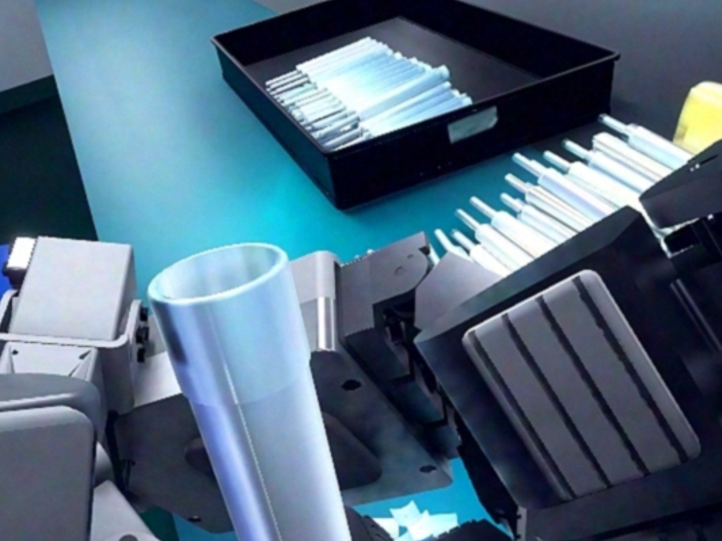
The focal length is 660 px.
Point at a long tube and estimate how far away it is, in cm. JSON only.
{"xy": [247, 320], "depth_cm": 7.0}
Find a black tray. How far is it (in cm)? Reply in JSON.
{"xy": [515, 111], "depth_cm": 64.6}
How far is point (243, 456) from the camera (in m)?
0.078
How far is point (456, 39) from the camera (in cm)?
92.1
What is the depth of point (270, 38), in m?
1.030
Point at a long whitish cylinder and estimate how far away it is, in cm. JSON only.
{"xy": [528, 239], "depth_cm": 48.9}
